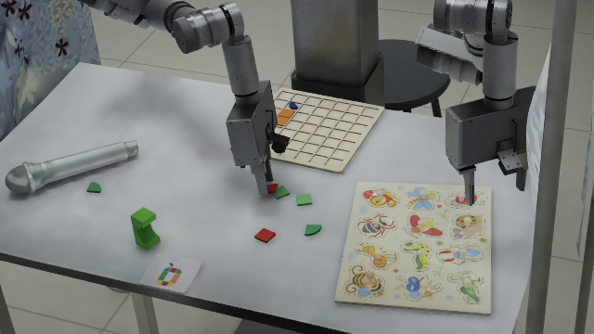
From the camera, how far is the silver microphone near column 36, row 172? (in feet)
6.0 ft
From the camera, how far is the white pattern card near column 186, row 270? (in feet)
5.5 ft
From the camera, how far is the wooden puzzle board near column 441, row 301? (in feet)
5.1 ft
From the camera, how far is point column 470, row 210? (in feet)
5.7 ft
From the camera, how far is point column 499, row 260? (in feet)
5.4 ft
From the camera, how far is point column 126, row 78? (in feet)
7.1 ft
Camera distance of point column 472, row 37? (in feet)
5.0 ft
Guess how far point column 375, row 277 is from the lens. (in feet)
5.3 ft
